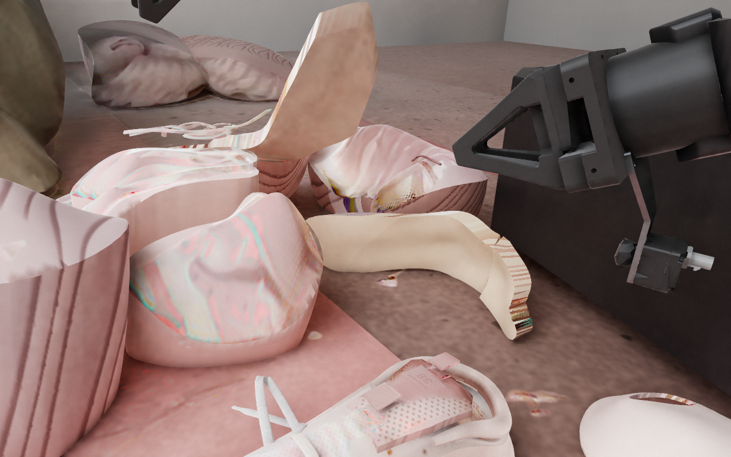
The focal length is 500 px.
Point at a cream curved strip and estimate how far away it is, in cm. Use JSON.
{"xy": [404, 237], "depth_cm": 63.3}
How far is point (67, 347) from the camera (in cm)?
36.2
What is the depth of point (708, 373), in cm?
43.4
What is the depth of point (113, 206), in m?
0.496
